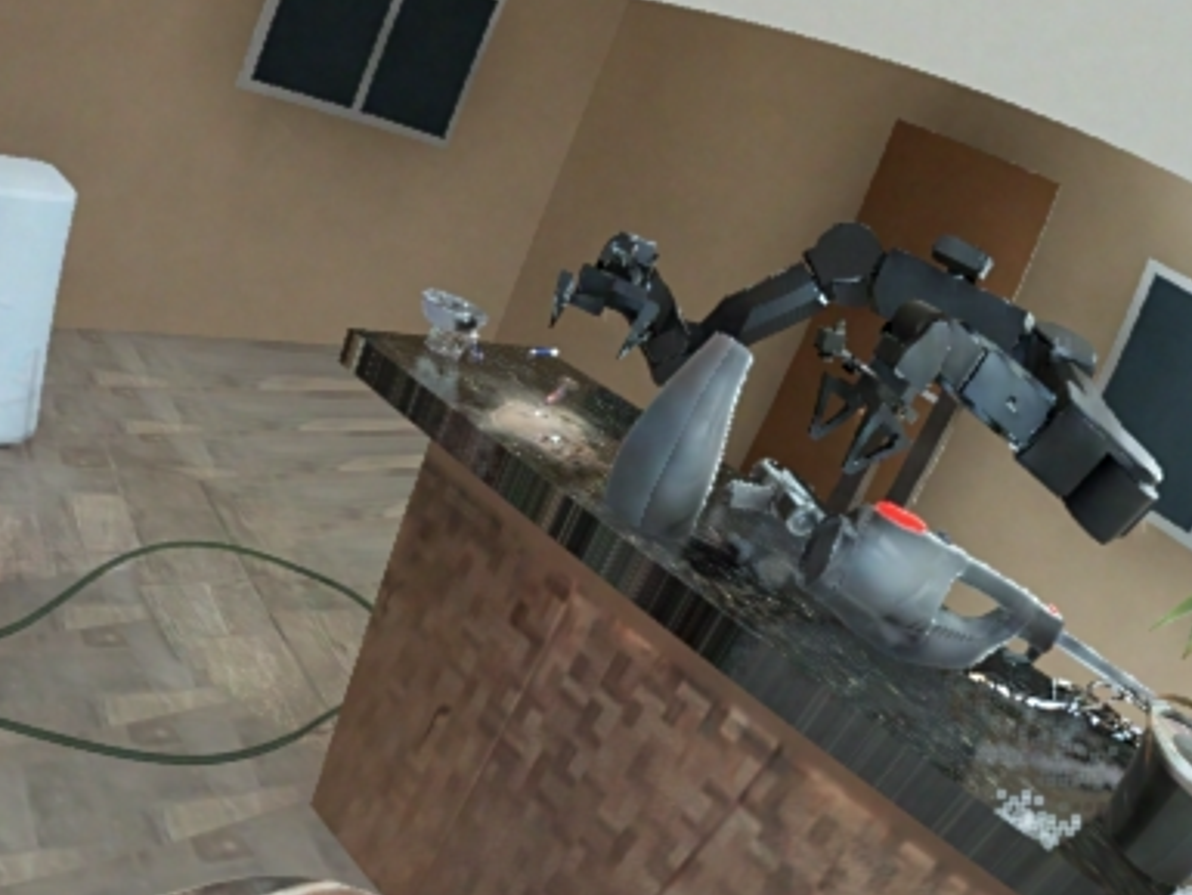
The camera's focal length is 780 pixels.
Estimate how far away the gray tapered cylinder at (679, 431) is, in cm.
74.3
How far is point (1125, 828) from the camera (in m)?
0.440
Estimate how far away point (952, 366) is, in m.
0.793
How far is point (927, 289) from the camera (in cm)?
114.1
